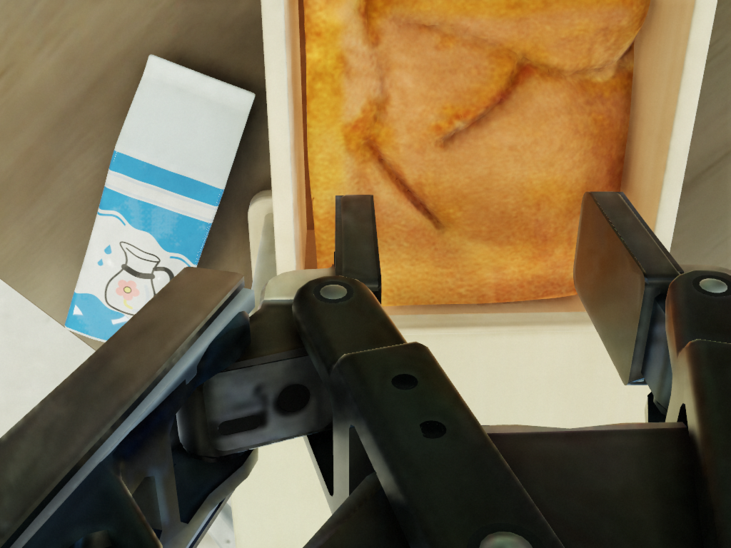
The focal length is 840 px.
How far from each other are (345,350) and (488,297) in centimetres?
16.8

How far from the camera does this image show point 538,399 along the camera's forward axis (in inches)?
9.72

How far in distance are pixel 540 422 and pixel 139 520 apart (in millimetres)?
184

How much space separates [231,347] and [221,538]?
1.122 metres

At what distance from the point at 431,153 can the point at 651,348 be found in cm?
12.3

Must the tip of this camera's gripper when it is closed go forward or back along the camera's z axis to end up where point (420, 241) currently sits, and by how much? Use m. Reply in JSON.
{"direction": "forward", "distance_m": 0.091}

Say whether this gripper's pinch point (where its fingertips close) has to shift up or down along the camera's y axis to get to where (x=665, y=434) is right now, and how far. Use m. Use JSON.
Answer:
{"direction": "down", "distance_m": 0.027}

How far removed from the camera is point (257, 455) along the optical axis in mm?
129

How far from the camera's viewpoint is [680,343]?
0.369 feet

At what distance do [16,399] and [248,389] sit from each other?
4.034 ft

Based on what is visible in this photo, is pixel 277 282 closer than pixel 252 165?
Yes

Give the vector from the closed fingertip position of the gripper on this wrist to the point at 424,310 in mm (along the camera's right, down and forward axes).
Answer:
(-3, 20, 100)

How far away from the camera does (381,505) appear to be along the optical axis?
89mm

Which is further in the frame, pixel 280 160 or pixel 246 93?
pixel 246 93

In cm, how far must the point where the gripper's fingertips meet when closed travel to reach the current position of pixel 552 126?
8.5

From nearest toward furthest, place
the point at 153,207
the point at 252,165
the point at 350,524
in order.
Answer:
the point at 350,524
the point at 153,207
the point at 252,165

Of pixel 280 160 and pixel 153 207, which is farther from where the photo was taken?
pixel 153 207

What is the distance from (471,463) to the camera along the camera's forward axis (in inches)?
3.33

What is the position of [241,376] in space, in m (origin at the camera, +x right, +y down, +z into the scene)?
(-0.017, 0.014, 0.118)

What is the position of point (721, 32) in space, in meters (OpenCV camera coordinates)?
(0.131, -0.089, 0.308)

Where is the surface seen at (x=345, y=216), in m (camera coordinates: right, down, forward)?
(-0.004, -0.010, 0.154)

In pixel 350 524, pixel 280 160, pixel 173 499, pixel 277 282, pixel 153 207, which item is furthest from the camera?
pixel 153 207

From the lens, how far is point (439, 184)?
251mm

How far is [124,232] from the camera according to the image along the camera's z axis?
0.295 m

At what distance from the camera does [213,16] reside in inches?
11.80

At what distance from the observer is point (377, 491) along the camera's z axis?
0.091 metres

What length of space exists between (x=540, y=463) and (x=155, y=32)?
0.828ft
